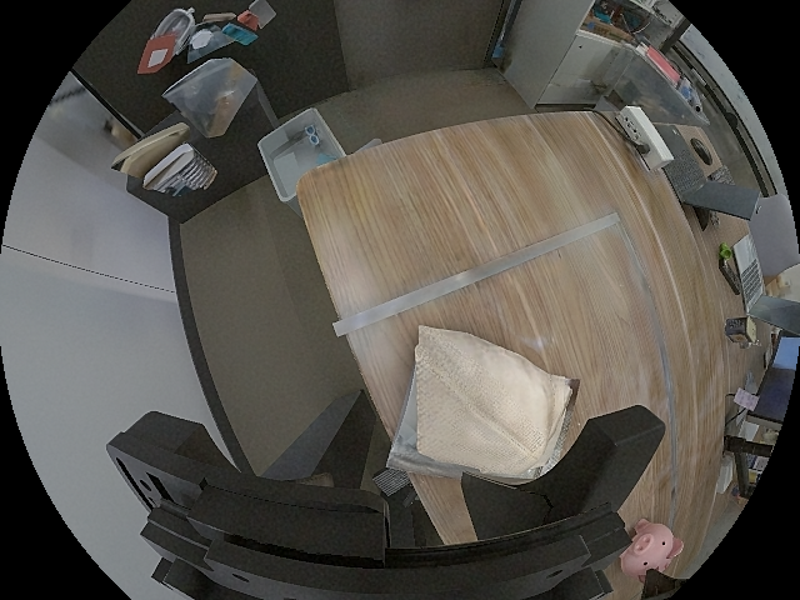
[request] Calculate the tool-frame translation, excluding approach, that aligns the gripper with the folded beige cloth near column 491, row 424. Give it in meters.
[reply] Right: 0.099 meters, down: 0.056 meters
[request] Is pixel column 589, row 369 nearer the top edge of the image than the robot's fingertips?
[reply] Yes
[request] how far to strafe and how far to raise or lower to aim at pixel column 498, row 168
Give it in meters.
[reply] Right: 0.145 meters, up: 0.231 meters
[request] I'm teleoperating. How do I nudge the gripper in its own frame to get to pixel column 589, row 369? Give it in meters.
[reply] Right: 0.265 meters, down: 0.035 meters, forward: 0.170 meters
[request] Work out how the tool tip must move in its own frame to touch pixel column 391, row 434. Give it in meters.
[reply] Left: 0.005 meters, down: 0.092 meters, forward: 0.149 meters
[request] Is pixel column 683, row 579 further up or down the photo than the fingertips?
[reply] Down
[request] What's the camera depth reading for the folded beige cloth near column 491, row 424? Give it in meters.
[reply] 0.257 meters
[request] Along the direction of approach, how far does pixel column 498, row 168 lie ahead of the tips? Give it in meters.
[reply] 0.269 meters
